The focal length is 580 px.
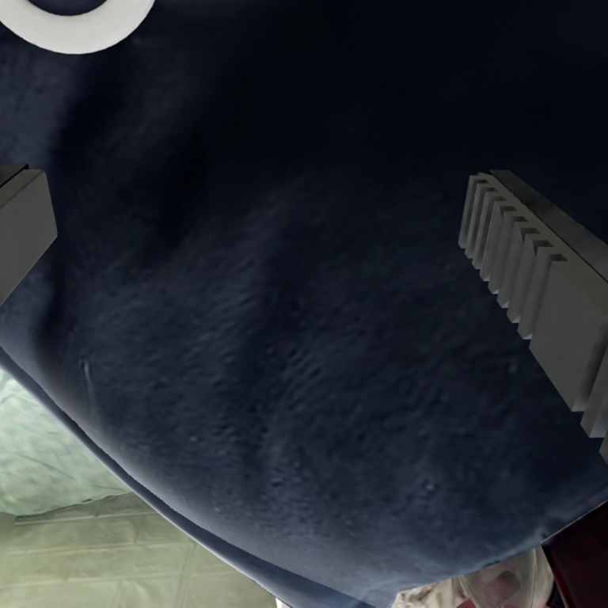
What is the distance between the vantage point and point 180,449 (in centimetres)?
20.7

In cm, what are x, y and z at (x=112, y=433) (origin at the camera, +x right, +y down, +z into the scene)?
(-7.3, 5.0, 22.1)

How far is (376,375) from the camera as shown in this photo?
0.585 feet

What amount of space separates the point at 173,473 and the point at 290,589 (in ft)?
0.41

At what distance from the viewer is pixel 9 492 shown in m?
1.04

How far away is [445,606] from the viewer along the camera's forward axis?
622 mm

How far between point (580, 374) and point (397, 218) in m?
0.12

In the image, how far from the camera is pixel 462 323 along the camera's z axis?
17.3cm

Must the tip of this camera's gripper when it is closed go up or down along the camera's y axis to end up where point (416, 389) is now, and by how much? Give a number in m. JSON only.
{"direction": "down", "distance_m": 0.042}

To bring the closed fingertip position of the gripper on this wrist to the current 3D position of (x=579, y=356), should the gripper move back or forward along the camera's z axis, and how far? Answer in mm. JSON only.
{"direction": "back", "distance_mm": 36}

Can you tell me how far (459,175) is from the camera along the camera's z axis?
0.562 feet

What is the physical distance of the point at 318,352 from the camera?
0.18 metres

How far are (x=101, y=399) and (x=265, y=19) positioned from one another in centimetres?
13.8

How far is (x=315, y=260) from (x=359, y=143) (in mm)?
38

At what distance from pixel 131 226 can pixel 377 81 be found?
88 millimetres

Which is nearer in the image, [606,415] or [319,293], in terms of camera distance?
[606,415]

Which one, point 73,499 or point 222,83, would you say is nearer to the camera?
point 222,83

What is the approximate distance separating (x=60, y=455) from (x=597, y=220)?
0.99 m

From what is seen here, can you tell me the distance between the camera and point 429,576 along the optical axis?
21.4 cm

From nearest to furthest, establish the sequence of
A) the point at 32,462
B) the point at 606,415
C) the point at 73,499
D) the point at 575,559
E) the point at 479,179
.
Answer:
the point at 606,415 → the point at 479,179 → the point at 575,559 → the point at 32,462 → the point at 73,499

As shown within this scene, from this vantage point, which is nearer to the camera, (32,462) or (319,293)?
(319,293)

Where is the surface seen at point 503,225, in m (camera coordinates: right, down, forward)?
(0.028, -0.011, 0.080)

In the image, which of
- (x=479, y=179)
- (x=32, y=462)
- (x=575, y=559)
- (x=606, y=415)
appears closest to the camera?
(x=606, y=415)

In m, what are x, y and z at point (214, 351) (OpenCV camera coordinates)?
(-0.030, 0.016, 0.193)

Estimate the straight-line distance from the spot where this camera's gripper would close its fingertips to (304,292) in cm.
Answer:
8.9

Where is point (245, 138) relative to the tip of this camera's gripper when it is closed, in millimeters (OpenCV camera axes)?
(-11, -33, 78)

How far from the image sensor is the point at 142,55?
168mm
